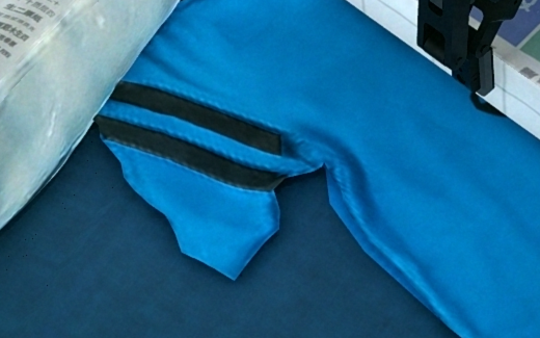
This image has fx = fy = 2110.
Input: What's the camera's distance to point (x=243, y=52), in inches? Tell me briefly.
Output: Measured from the camera, point (x=243, y=52) is 46.6 inches away.
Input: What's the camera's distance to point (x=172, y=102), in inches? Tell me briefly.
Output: Measured from the camera, point (x=172, y=102) is 45.6 inches away.
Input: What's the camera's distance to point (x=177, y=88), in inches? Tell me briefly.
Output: Measured from the camera, point (x=177, y=88) is 45.9 inches away.
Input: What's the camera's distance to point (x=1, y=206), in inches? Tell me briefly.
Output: Measured from the camera, point (x=1, y=206) is 43.9 inches away.
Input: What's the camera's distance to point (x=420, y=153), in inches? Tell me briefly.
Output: Measured from the camera, point (x=420, y=153) is 44.7 inches away.
